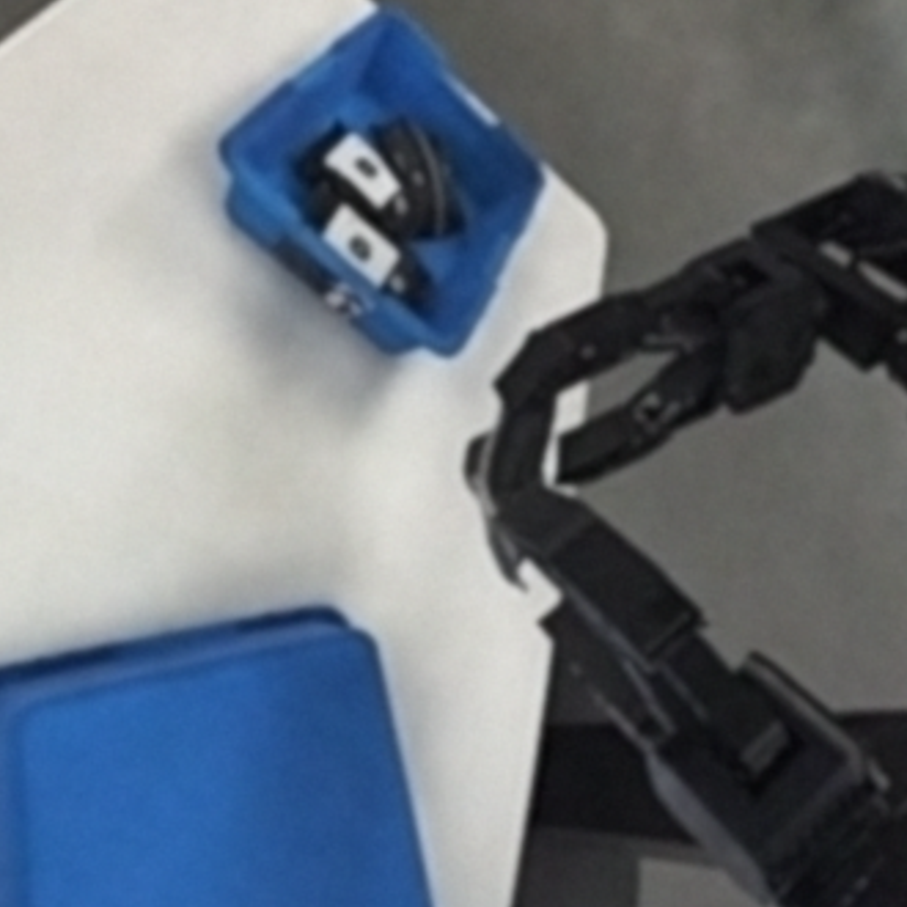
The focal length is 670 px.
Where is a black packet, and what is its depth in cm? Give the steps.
Pixel: (347, 160)
Opposite edges: (313, 143), (412, 241)
Size in pixels = √((412 - 313)² + (241 - 143)²) = 139 px
True size ≈ 12.5 cm
Distance from the camera = focal length × true size / size in pixels = 670 × 12.5 / 139 = 60.3 cm
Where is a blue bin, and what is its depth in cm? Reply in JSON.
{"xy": [504, 177], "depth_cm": 73.3}
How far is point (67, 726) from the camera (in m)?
0.299
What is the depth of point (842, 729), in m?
0.211
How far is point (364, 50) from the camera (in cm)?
64.9
